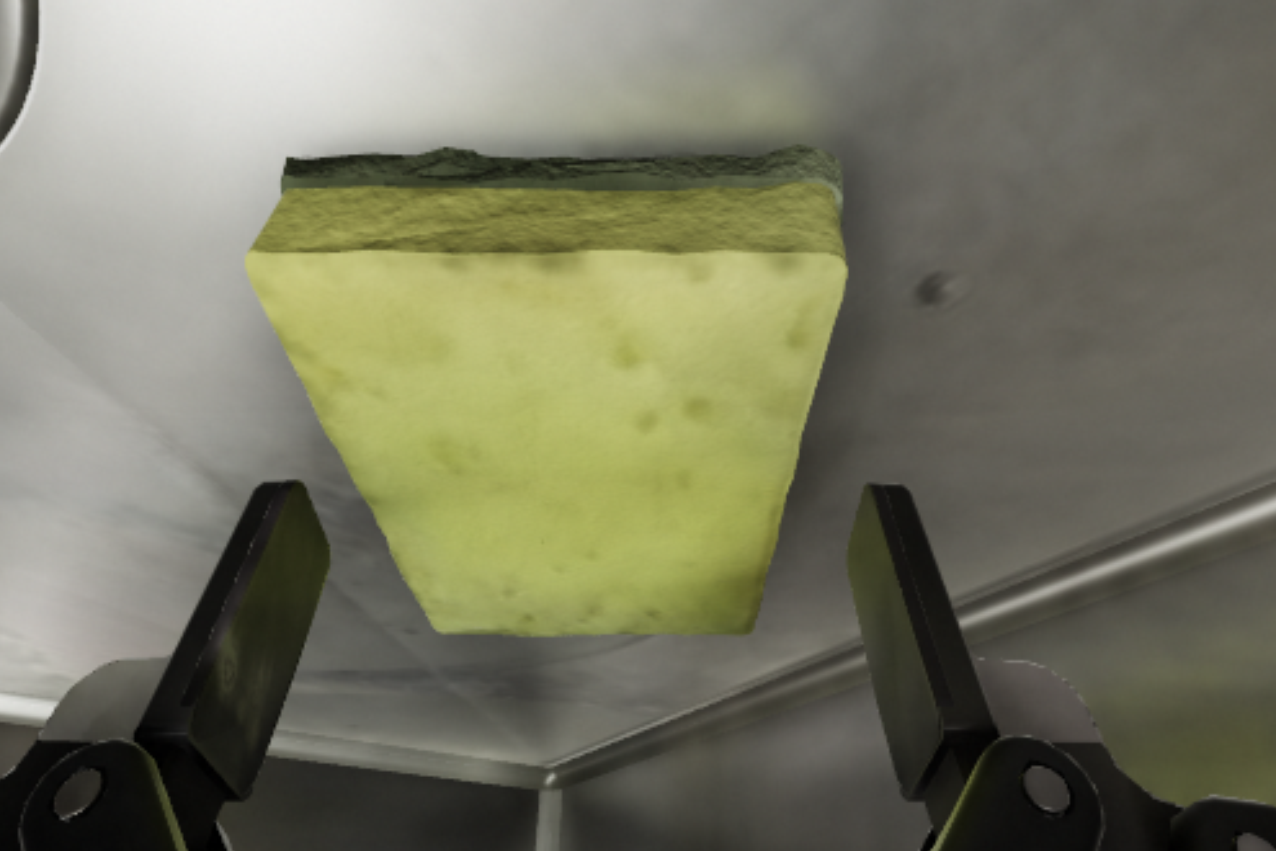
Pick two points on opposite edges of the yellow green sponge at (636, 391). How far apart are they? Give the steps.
True size: about 6.9 cm
Edge pixels: (307, 394), (814, 390)
Size in pixels = sqrt((814 - 307)^2 + (394 - 390)^2) = 507 px
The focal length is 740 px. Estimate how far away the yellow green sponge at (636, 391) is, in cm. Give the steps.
Distance from the camera = focal length * true size / size in pixels = 740 * 6.9 / 507 = 10.1 cm
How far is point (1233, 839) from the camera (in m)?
0.073
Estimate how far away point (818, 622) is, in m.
0.201
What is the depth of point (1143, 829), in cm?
7.8
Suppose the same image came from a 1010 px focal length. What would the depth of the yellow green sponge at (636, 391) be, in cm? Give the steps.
Distance from the camera = focal length * true size / size in pixels = 1010 * 6.9 / 507 = 13.7 cm
